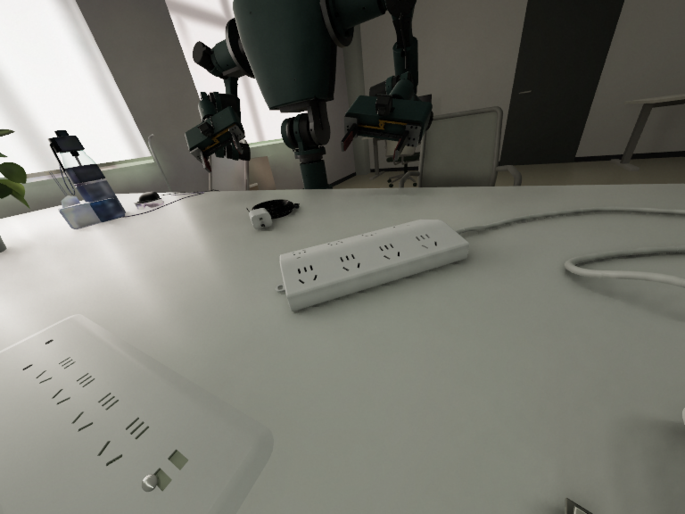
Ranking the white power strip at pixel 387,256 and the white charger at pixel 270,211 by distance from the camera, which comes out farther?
The white charger lies farther out.
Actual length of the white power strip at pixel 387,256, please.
213 millimeters or so.
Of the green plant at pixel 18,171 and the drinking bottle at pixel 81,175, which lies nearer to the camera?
That would be the green plant.
